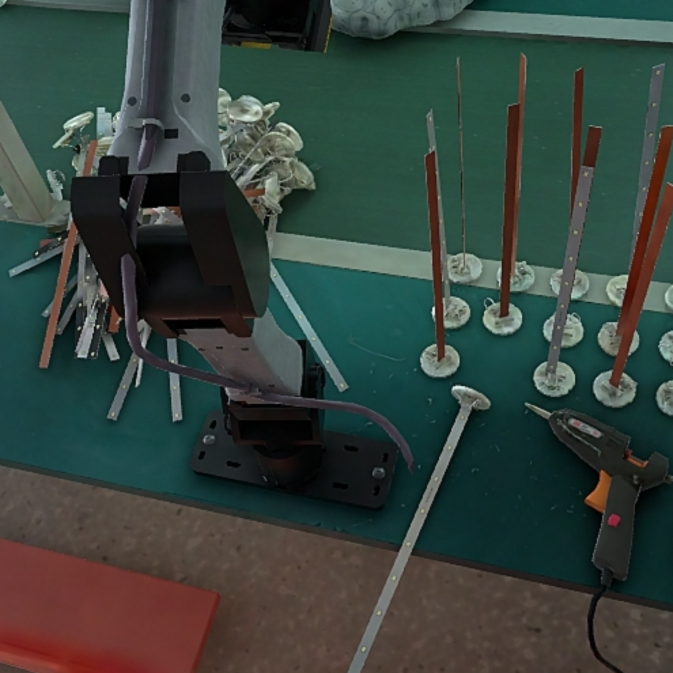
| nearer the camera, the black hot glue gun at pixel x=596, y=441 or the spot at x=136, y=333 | spot at x=136, y=333 |
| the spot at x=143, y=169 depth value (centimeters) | 52.3 |
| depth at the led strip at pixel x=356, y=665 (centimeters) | 82.9 |
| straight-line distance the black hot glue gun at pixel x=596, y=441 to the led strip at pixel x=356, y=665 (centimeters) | 29.6 |
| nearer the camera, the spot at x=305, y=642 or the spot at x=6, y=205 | spot at x=6, y=205 |
